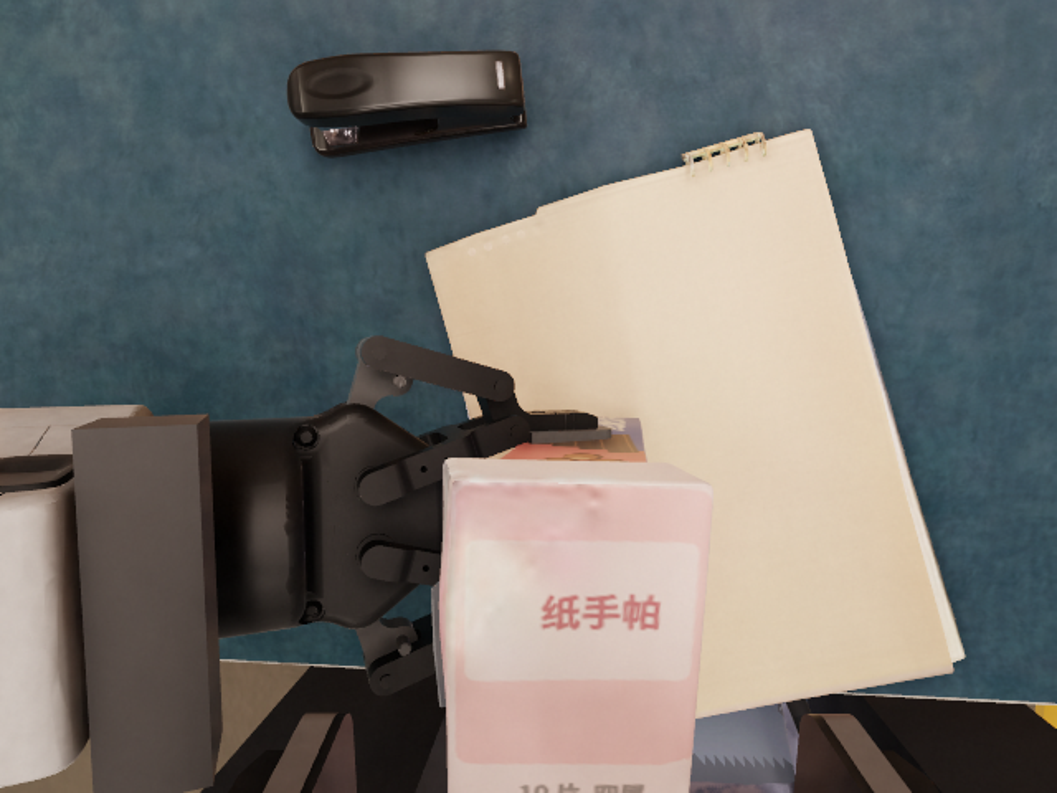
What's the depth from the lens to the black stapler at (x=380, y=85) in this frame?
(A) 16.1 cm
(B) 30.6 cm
(B) 30.6 cm
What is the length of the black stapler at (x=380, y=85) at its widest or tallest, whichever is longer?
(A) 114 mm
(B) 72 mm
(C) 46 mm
(A) 114 mm
